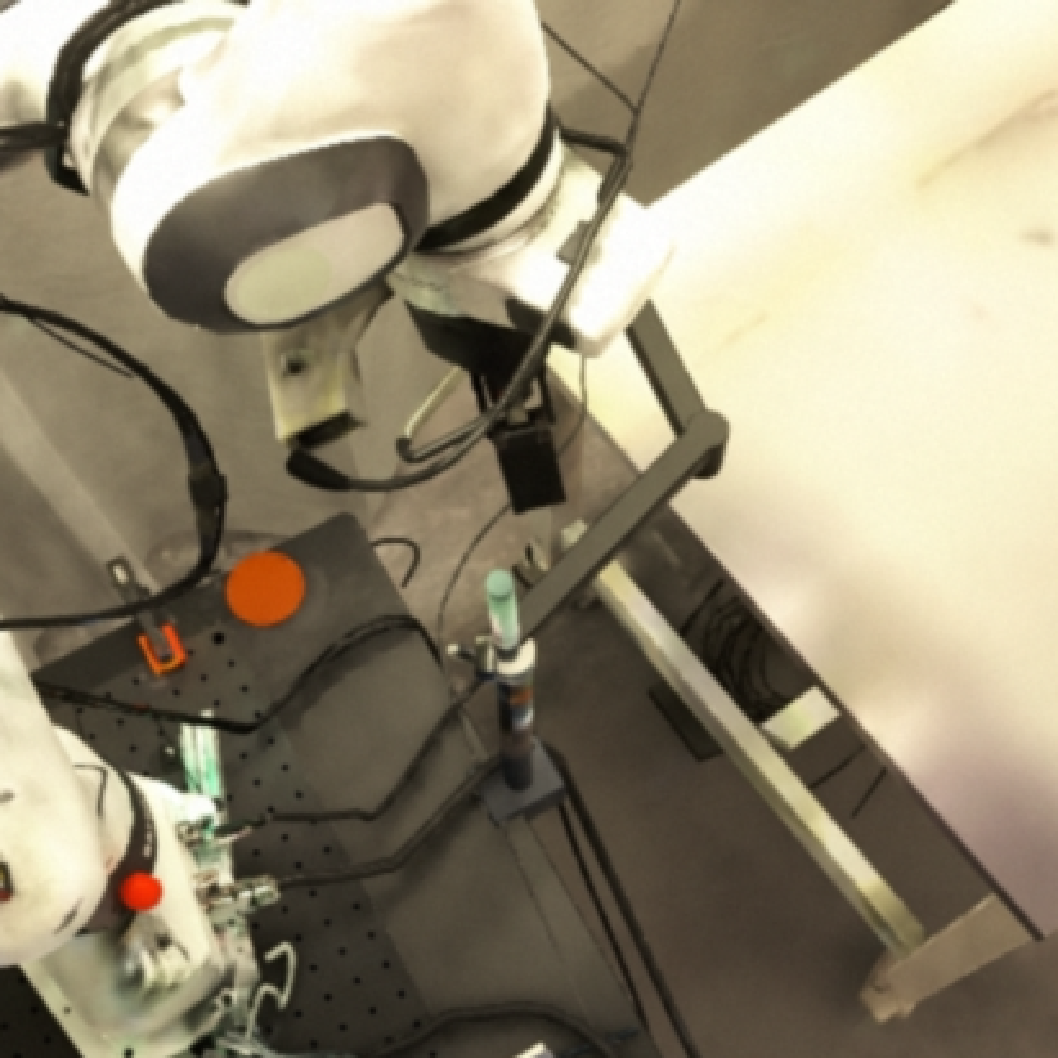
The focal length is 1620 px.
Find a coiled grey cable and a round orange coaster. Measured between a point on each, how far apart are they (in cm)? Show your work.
Coiled grey cable: at (256, 1046), depth ≈ 120.4 cm
Round orange coaster: at (250, 601), depth ≈ 137.5 cm
Gap across the image ≈ 32.7 cm
Depth gap = 137.5 - 120.4 = 17.1 cm
Straight-line distance = sqrt(gap across the image^2 + depth gap^2) = sqrt(32.7^2 + 17.1^2) = 36.9 cm
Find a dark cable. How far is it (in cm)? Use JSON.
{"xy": [469, 788], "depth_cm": 127.4}
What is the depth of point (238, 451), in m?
2.048
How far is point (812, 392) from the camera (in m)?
1.540
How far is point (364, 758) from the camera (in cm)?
132.4
